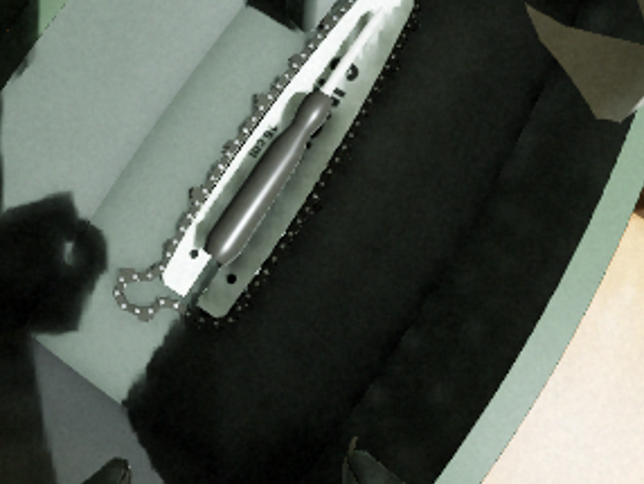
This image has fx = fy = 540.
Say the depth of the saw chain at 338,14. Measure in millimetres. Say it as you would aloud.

Two hundred forty-five millimetres.

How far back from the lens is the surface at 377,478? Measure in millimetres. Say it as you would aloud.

Eighty-one millimetres.

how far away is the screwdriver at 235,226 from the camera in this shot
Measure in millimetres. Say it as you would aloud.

Two hundred sixteen millimetres.

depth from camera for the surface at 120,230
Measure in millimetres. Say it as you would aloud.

Two hundred thirty-one millimetres.

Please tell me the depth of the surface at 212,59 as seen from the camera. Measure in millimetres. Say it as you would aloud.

Two hundred forty-one millimetres.

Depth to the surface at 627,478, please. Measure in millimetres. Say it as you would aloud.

Two hundred forty-seven millimetres.

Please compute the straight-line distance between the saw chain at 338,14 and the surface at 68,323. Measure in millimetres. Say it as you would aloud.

One hundred ninety-five millimetres.

